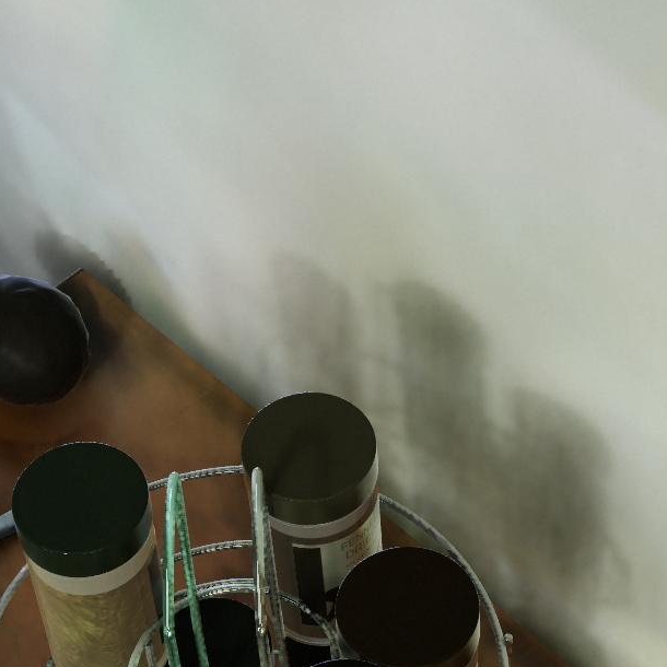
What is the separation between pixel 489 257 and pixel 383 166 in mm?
53

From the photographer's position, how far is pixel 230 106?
82.2 cm

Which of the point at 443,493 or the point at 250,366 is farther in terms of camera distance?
the point at 250,366

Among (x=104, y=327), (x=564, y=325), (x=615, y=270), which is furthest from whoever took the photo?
(x=104, y=327)

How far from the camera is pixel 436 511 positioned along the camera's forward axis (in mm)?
906

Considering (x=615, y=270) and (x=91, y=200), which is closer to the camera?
(x=615, y=270)

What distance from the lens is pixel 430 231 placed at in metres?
0.761

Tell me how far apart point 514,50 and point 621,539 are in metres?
0.222

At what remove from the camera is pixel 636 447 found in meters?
0.743

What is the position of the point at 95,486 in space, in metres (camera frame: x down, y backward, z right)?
(0.049, -0.676, -0.076)

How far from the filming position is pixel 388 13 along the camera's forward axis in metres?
0.694

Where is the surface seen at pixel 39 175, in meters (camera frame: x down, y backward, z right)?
(-0.076, -1.022, -0.141)

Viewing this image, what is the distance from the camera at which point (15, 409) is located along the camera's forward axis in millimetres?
1000

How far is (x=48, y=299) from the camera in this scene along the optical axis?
3.192 ft

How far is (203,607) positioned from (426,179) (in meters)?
0.185

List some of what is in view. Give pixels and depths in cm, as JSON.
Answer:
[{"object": "wire spice rack", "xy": [173, 507], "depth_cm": 63.9}, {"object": "avocado", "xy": [37, 338], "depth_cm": 96.0}]

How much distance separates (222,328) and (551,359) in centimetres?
24.8

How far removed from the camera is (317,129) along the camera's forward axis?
2.558ft
